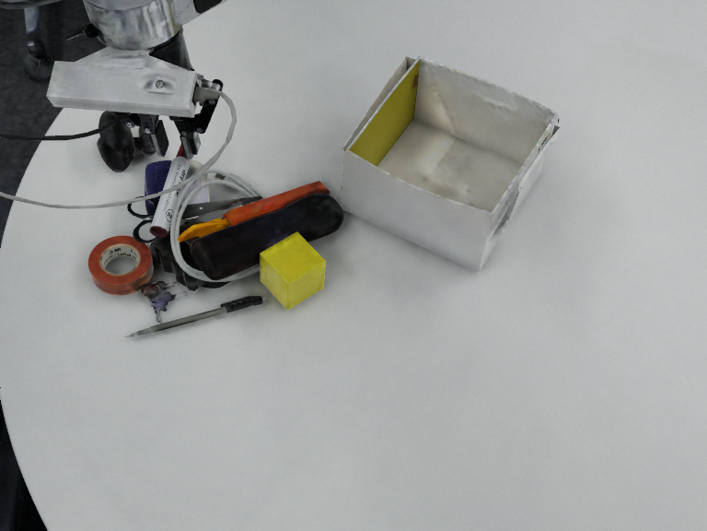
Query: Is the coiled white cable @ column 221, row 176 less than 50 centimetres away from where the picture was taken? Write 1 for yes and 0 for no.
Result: 0
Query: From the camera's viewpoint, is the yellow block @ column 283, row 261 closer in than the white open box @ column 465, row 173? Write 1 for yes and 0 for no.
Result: 1
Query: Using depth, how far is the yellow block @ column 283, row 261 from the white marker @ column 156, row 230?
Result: I'd say 13.8 centimetres.
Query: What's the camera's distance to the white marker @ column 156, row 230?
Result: Close to 98.8 centimetres.
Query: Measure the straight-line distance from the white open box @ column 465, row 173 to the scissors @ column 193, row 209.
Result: Around 32.7 centimetres.
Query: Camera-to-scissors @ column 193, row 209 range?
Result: The scissors @ column 193, row 209 sit about 102.8 centimetres away.
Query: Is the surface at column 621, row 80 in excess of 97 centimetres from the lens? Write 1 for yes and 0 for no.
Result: 1
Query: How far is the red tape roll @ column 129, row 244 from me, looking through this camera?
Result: Estimated at 101.2 centimetres.
